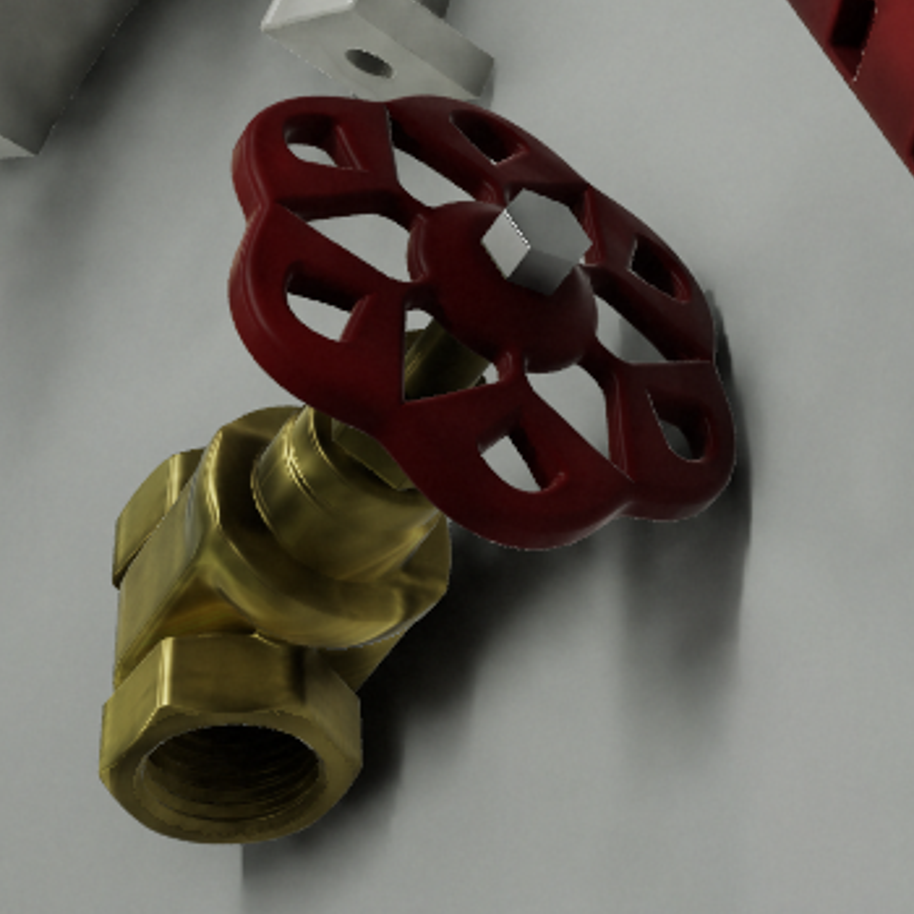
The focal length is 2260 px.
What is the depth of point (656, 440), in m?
0.194
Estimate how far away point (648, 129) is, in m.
0.241
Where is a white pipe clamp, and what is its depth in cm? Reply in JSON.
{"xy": [338, 3], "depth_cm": 26.1}
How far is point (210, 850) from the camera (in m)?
0.233
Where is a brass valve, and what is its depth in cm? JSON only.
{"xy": [223, 630], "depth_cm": 21.5}
